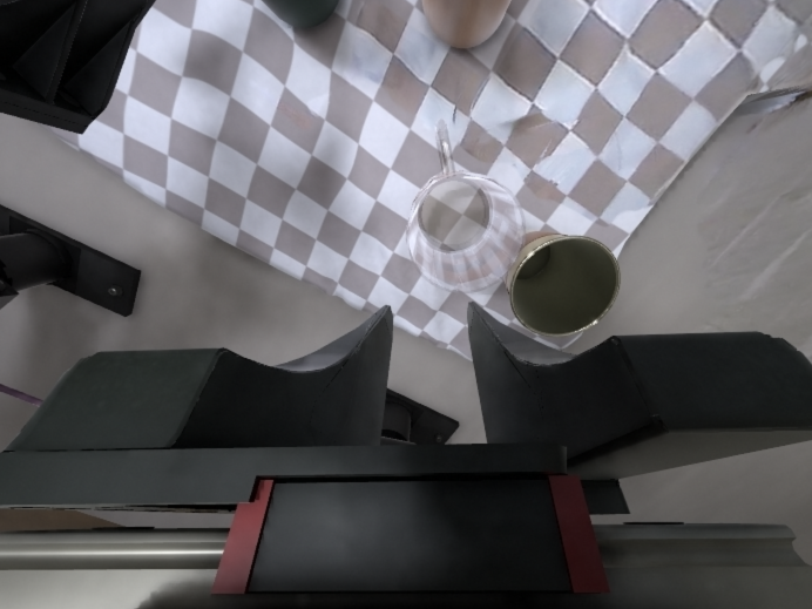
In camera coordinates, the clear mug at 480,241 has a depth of 0.297 m.
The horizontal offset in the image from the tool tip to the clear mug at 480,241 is 0.054 m right.
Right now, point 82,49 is 0.202 m from the gripper tips.
